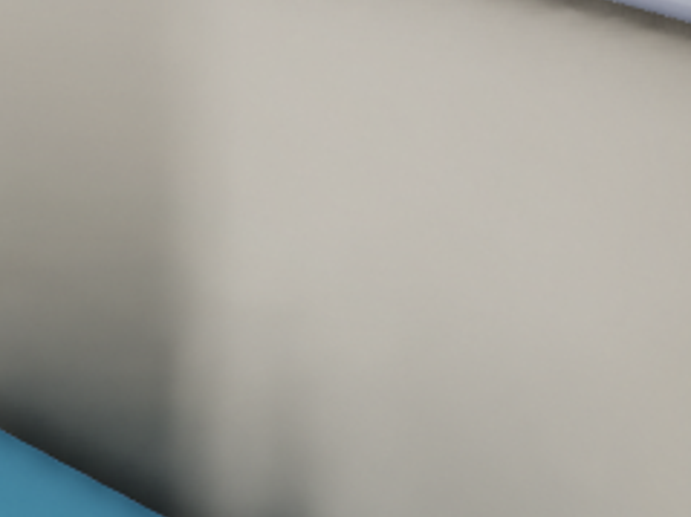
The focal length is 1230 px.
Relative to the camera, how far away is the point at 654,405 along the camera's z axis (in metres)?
0.211

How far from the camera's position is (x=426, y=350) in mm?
207

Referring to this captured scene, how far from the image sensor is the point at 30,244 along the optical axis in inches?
7.89

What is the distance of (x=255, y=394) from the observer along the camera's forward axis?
0.677 feet

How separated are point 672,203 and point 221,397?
81 millimetres

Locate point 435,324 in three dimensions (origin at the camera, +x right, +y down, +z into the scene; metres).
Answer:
(0.015, 0.011, 0.207)

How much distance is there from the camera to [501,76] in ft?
0.661

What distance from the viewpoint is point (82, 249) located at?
20.1 centimetres

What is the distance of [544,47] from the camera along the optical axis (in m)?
0.201

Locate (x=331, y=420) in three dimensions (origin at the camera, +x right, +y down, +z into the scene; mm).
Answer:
(-3, 27, 208)

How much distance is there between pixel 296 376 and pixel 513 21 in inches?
2.71

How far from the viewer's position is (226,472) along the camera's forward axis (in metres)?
0.208

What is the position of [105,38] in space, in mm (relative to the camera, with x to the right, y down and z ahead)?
(-39, -36, 196)

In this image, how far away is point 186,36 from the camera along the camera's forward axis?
0.647 feet
